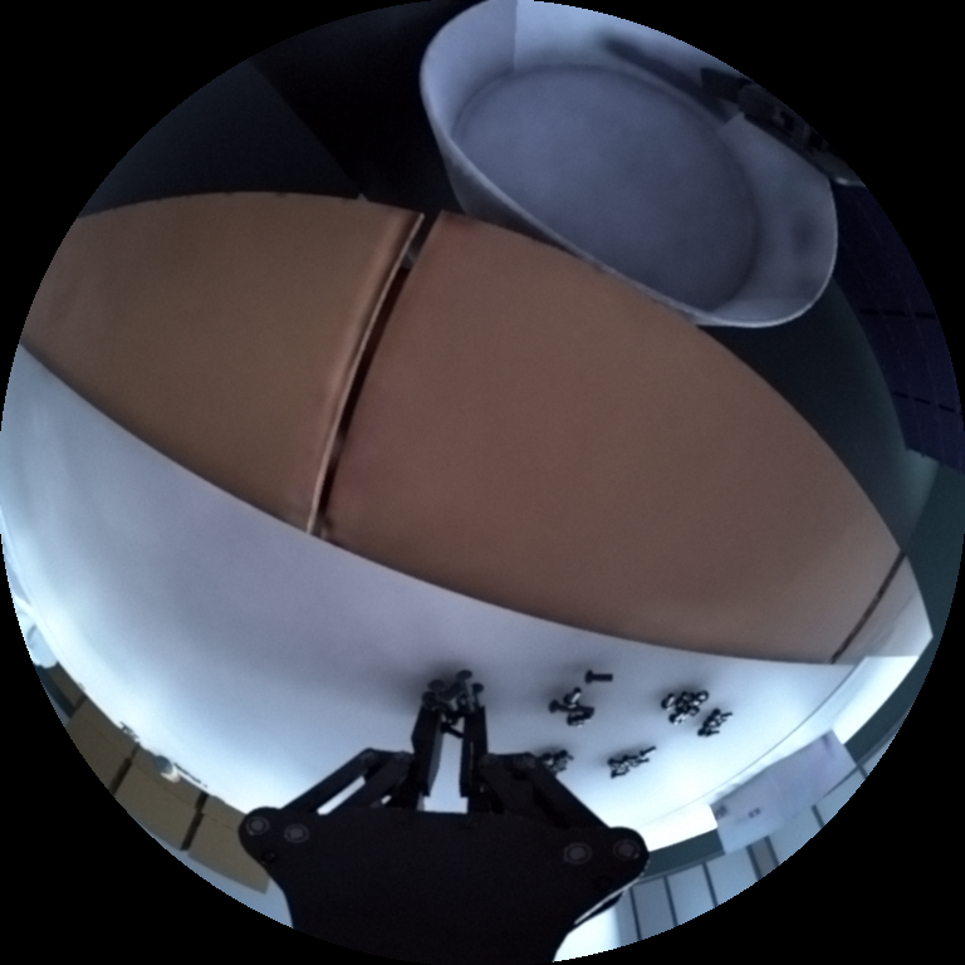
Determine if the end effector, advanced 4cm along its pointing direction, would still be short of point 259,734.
No
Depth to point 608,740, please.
11.6cm
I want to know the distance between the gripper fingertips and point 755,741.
27.8cm
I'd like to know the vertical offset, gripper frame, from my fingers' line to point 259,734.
Down by 6.5cm
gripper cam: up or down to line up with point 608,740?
Down
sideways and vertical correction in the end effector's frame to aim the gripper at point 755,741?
Right by 24.0cm and down by 13.2cm
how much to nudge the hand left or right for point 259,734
Left by 12.4cm
